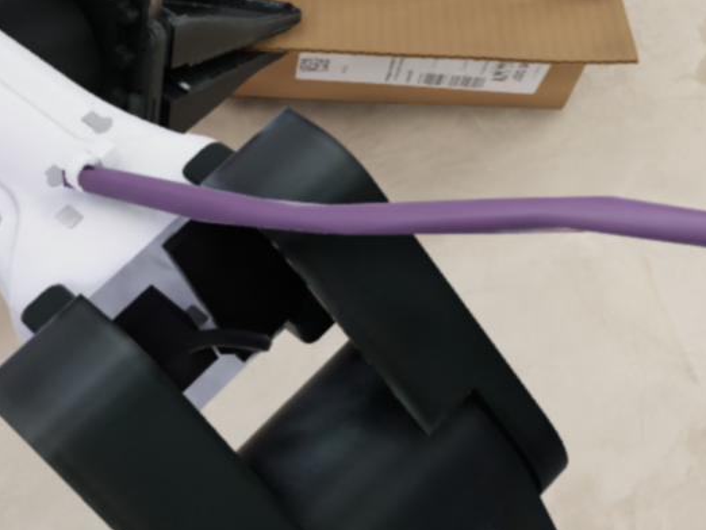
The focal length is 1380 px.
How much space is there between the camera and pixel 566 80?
732 mm

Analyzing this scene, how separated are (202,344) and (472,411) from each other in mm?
72

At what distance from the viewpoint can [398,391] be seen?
312mm

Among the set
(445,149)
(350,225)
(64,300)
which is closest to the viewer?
(350,225)

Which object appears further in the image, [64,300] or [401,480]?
[401,480]

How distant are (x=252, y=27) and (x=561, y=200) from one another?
13.92 inches

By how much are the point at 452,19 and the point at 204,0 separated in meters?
0.111

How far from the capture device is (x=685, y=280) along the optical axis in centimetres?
74.7

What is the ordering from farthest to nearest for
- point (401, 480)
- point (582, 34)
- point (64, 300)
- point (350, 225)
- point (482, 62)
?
1. point (482, 62)
2. point (582, 34)
3. point (401, 480)
4. point (64, 300)
5. point (350, 225)

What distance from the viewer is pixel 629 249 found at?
0.751 meters

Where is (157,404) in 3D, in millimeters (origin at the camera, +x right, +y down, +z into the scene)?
(-40, 29, 285)

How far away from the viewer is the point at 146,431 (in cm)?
28.5

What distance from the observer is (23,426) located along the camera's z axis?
27.8 cm

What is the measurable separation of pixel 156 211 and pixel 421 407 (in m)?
0.074

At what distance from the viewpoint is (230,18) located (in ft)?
1.873

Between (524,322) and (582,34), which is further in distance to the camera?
(524,322)

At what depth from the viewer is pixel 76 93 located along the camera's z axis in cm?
34.4

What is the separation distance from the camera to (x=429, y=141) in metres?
0.765

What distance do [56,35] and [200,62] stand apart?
70mm

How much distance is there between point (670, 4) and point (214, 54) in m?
0.337

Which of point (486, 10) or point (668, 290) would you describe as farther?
point (668, 290)

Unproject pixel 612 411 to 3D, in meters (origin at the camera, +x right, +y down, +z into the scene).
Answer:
(0.136, 0.077, 0.723)

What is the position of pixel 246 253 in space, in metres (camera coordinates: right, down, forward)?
(-0.024, -0.003, 0.319)
